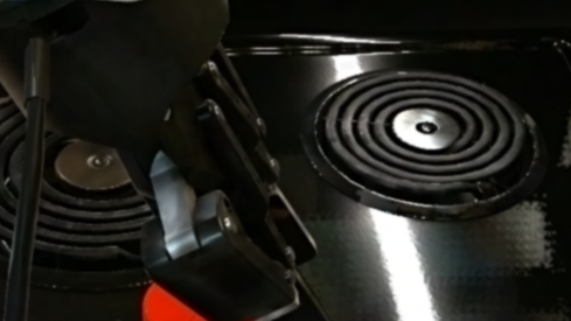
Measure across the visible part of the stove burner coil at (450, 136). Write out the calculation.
True size ≈ 14.6 cm
Edges: (325, 117), (522, 148)
Size in the image = √((522 - 325)² + (148 - 117)²) = 199 px
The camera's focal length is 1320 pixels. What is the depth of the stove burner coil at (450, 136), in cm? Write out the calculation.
Distance = focal length × true size / size in the image = 1320 × 14.6 / 199 = 96.8 cm
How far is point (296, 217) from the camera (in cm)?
50.3
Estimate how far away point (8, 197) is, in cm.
86.7
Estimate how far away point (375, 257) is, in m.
0.87
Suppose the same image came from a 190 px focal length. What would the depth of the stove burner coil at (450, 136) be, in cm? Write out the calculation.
Distance = focal length × true size / size in the image = 190 × 14.6 / 199 = 13.9 cm
